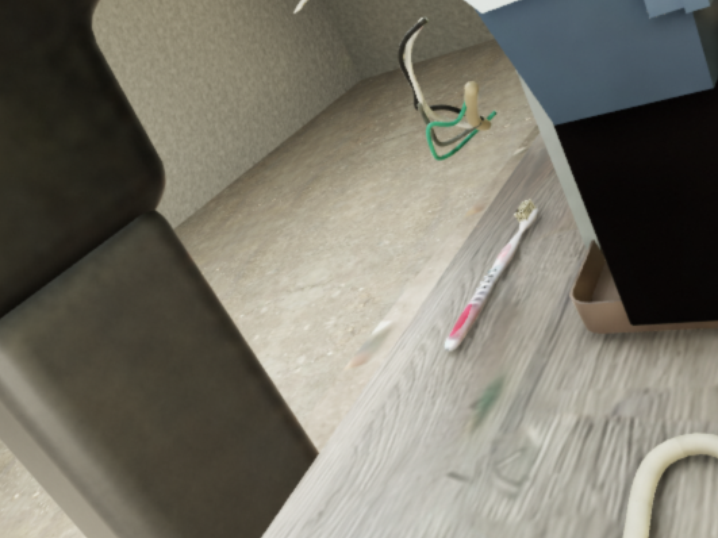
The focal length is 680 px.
- What's the depth to the spot at pixel x=206, y=289?
- Somewhere near 55.2 cm.
- how far between the spot at pixel x=638, y=215 and the spot at pixel x=206, y=289
- Around 34.3 cm, point to point.
- How far away from the viewer does the white power cord near x=636, y=518 sit?
- Somewhere near 27.4 cm.
- Which is further into the scene, the spot at pixel x=403, y=266 or the spot at pixel x=638, y=215?
- Looks like the spot at pixel x=403, y=266.
- What distance is the spot at pixel x=68, y=429 from the camera at?
- Depth: 46.3 cm.
- How far does the camera sit from the spot at pixel x=460, y=207?
- About 234.1 cm.
